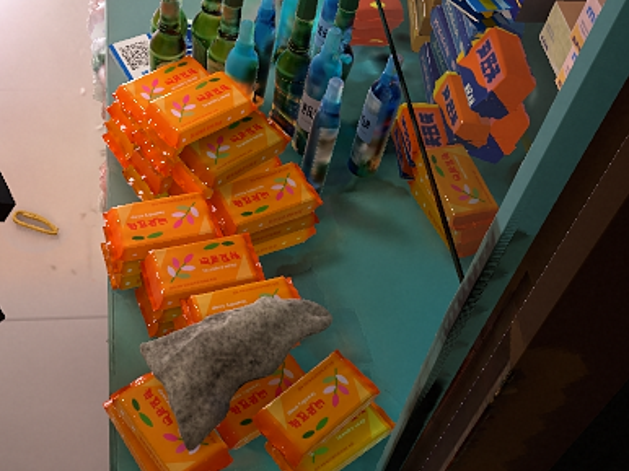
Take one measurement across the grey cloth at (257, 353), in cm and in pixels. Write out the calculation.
Physical span: about 19.2 cm
Edge pixels: (168, 396), (332, 318)
Span in the image = sqrt((332 - 168)^2 + (396 - 318)^2) = 182 px
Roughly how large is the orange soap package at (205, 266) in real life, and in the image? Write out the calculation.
Physical span: about 13.0 cm
Edge pixels: (145, 284), (255, 252)
Span in the image = sqrt((255 - 145)^2 + (284 - 252)^2) = 115 px
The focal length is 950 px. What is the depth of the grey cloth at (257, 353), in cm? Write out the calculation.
Distance = focal length * physical span / span in the image = 950 * 19.2 / 182 = 100.2 cm
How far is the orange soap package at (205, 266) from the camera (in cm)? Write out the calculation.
Distance = focal length * physical span / span in the image = 950 * 13.0 / 115 = 107.4 cm
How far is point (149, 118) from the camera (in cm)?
113.7
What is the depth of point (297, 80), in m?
1.22
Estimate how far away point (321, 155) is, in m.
1.17
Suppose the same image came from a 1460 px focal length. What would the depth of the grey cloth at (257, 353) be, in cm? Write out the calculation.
Distance = focal length * physical span / span in the image = 1460 * 19.2 / 182 = 154.0 cm
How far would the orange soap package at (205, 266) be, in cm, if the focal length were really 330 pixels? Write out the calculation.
Distance = focal length * physical span / span in the image = 330 * 13.0 / 115 = 37.3 cm
